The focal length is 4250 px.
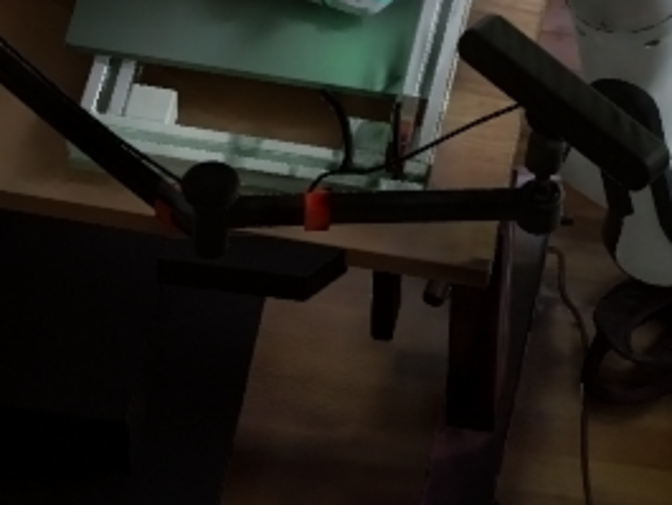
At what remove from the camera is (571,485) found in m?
4.389

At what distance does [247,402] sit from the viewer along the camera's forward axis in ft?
14.601

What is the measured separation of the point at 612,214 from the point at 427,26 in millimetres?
371

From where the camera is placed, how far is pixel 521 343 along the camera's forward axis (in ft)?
14.277

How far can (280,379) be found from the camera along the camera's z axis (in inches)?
176.00

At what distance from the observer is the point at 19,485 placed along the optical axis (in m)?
4.220

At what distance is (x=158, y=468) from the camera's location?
166.73 inches

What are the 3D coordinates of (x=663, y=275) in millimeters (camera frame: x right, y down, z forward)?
(270, 19, 3500)

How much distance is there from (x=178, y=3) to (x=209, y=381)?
2.100 feet

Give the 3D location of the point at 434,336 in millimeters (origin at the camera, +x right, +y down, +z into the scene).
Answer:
(105, 89, 4510)

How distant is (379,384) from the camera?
446.8 cm

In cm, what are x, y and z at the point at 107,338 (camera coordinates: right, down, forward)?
(-22.7, 8.6, 422.2)

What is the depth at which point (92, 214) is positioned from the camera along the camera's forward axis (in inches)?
145.23

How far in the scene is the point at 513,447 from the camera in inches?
173.95
